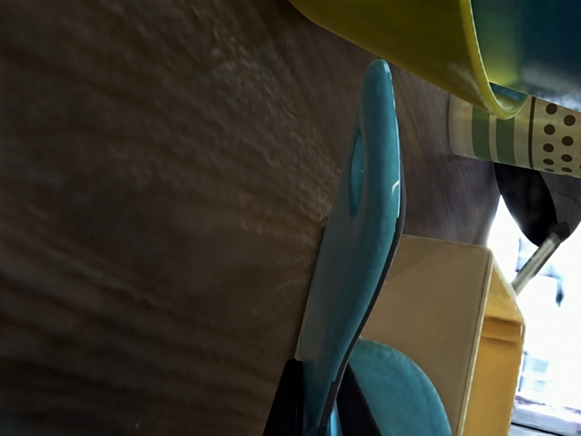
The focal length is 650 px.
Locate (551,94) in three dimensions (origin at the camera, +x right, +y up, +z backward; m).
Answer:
(0.066, 0.031, -0.165)

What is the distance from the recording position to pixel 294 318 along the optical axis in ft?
0.763

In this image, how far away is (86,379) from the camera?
0.143m

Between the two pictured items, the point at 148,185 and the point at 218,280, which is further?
the point at 218,280

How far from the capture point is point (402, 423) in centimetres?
13.1

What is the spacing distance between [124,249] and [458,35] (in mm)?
87

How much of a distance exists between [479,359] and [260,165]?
18.6 centimetres

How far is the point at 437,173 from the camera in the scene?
37.9 cm

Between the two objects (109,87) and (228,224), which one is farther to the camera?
(228,224)

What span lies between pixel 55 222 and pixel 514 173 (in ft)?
1.511

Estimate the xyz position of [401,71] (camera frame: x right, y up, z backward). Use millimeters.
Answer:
(51, 68, -302)

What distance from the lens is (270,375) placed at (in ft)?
0.725

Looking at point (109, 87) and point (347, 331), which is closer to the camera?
point (347, 331)

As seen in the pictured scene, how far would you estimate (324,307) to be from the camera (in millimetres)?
87

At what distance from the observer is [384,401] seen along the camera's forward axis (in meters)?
0.133

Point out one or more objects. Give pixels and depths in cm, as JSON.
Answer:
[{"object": "teal scooper", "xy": [396, 388], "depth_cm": 13.6}]

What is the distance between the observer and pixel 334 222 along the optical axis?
3.36 inches

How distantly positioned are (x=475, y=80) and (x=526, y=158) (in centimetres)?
24.2
